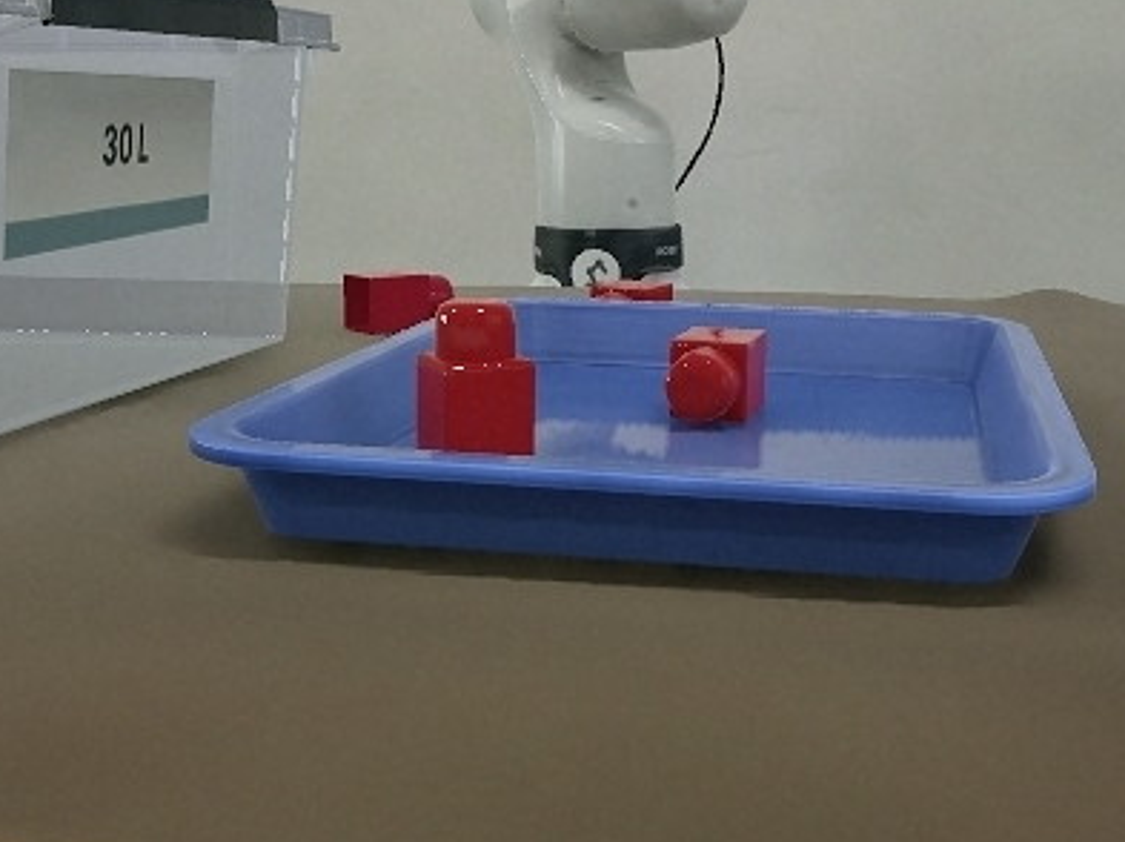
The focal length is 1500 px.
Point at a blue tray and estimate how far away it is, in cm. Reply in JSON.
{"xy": [834, 462], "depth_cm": 53.8}
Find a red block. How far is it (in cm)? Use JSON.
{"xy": [711, 373], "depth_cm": 57.4}
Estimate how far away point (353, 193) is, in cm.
174.0
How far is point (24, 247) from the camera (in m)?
0.548
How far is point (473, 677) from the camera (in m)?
0.341
